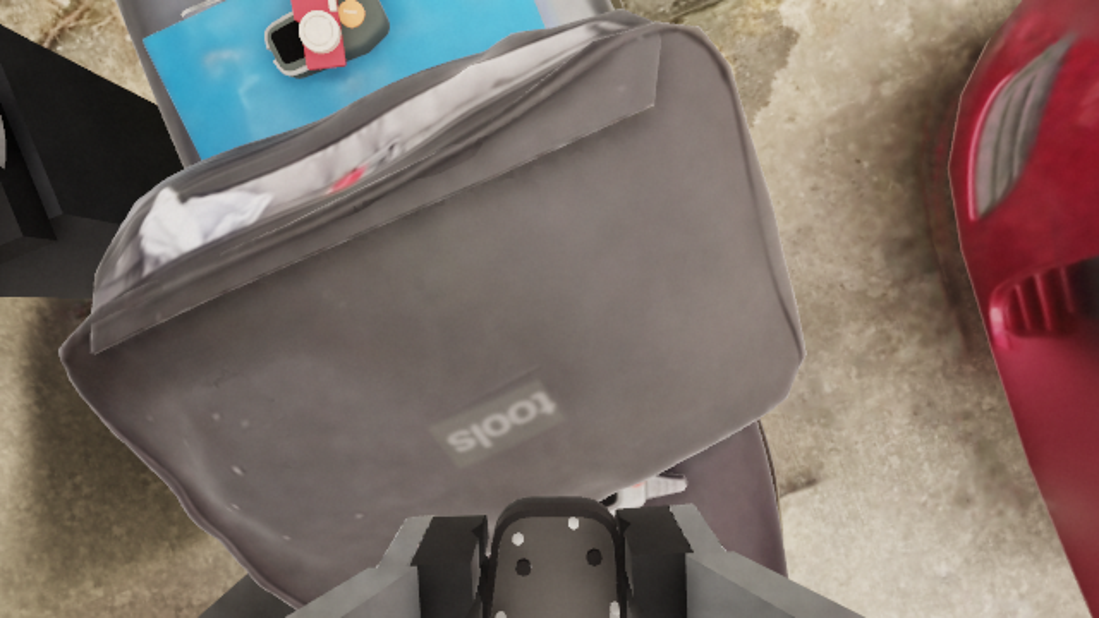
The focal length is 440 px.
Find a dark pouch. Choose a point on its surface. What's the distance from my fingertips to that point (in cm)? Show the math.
Where the fingertips would meet: at (552, 541), depth ≈ 8.6 cm
Dark pouch: at (564, 234), depth ≈ 12.6 cm
Forward = object depth - fingertip depth = 12.6 - 8.6 = 4.0 cm
Right of the fingertips ≈ 0.4 cm
Down from the fingertips ≈ -6.7 cm
Distance = √(forward² + right² + down²) = √(4.0² + 0.4² + (-6.7)²) = 7.8 cm
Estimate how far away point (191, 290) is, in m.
0.116
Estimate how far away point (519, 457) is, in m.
0.140
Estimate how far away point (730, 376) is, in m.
0.172
